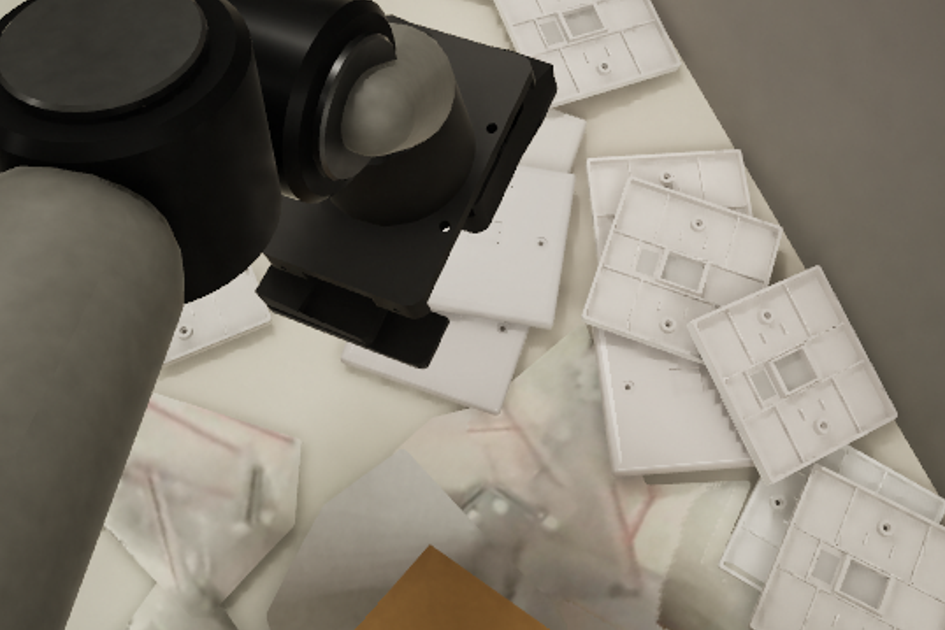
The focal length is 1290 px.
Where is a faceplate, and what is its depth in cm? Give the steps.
Position in the image: (807, 360)
Opposite edges: (753, 293), (832, 451)
Size in pixels = √((832 − 753)² + (451 − 293)²) = 177 px
Physical size ≈ 8.9 cm
Distance from the camera = focal length × physical size / size in pixels = 1290 × 8.9 / 177 = 64.9 cm
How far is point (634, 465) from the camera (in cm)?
64.5
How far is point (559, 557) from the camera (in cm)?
63.7
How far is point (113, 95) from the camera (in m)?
0.268
